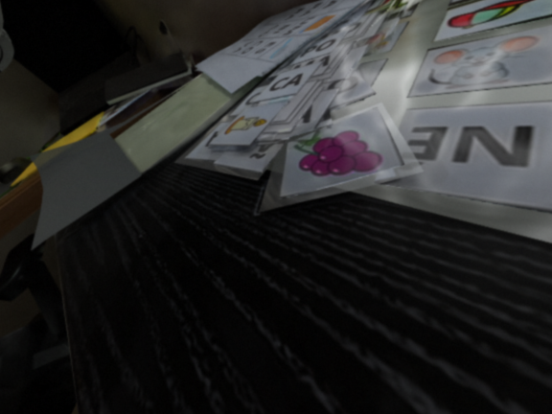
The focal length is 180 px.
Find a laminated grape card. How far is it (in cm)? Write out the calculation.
Pixel: (383, 151)
Opposite edges: (263, 197), (405, 139)
Span in the image = sqrt((405 - 263)**2 + (197 - 139)**2) = 153 px
Physical span ~ 6.5 cm
Distance from the camera = focal length * physical span / span in the image = 180 * 6.5 / 153 = 7.6 cm
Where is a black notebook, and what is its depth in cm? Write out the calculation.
Pixel: (126, 85)
Opposite edges: (104, 93), (188, 61)
Span in the image = sqrt((188 - 104)**2 + (93 - 61)**2) = 90 px
Physical span ~ 26.7 cm
Distance from the camera = focal length * physical span / span in the image = 180 * 26.7 / 90 = 53.4 cm
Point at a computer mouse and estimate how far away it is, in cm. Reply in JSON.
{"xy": [21, 163], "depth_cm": 50.0}
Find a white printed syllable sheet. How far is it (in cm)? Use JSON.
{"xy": [315, 17], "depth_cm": 23.0}
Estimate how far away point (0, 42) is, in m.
0.108
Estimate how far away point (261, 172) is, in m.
0.097
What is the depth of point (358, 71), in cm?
12.8
